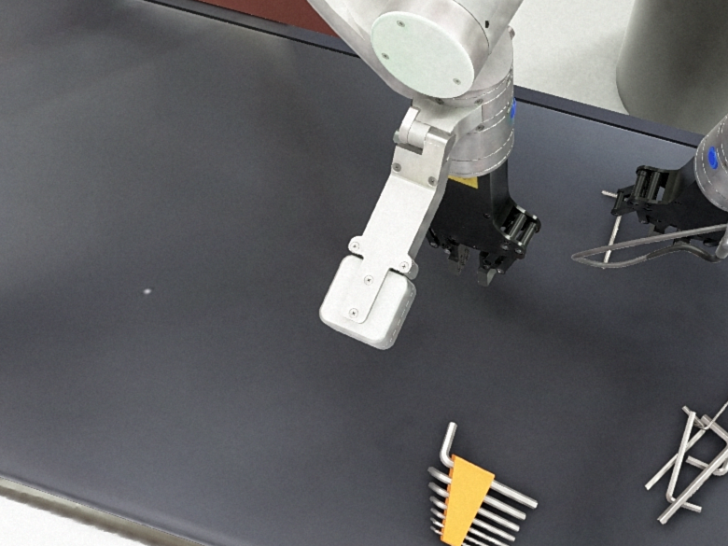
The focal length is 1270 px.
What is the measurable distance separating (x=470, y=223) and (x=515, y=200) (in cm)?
14.8

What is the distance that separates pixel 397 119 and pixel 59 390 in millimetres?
327

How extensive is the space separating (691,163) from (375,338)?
0.244 meters

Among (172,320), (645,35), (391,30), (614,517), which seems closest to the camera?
(391,30)

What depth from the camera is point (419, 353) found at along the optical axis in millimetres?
935

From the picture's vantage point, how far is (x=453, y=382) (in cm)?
92.8

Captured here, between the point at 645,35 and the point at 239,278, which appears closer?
the point at 239,278

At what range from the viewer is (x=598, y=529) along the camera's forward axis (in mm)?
894

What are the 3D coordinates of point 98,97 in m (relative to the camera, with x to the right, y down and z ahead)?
(-0.209, -0.138, 1.005)

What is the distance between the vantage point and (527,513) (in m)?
0.901

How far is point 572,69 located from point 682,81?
213mm

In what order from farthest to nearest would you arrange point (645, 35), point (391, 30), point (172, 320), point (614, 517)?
point (645, 35) > point (172, 320) > point (614, 517) > point (391, 30)

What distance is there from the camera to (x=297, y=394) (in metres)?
0.935

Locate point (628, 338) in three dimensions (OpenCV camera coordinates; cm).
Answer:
(19.3, 4.8, 92.5)

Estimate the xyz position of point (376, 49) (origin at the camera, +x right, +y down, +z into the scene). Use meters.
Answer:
(0.007, -0.117, 0.662)

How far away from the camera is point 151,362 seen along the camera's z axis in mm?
950

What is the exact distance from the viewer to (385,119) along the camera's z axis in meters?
0.982

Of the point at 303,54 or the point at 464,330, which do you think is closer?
the point at 464,330

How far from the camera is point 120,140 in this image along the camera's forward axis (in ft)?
3.265

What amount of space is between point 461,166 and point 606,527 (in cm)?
30.8

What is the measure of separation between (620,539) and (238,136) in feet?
1.363

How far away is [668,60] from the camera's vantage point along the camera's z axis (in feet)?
4.187

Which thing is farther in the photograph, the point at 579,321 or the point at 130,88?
the point at 130,88
